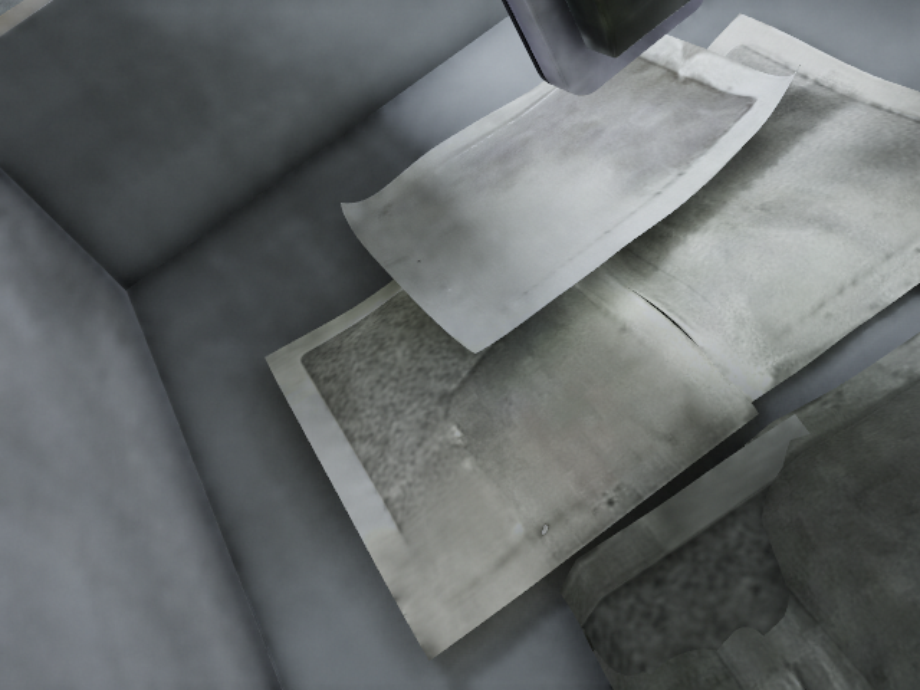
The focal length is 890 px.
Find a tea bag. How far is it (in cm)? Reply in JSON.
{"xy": [580, 173], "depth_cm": 16.7}
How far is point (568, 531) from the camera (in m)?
0.136
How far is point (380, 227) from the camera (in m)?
0.188
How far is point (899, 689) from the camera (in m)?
0.101
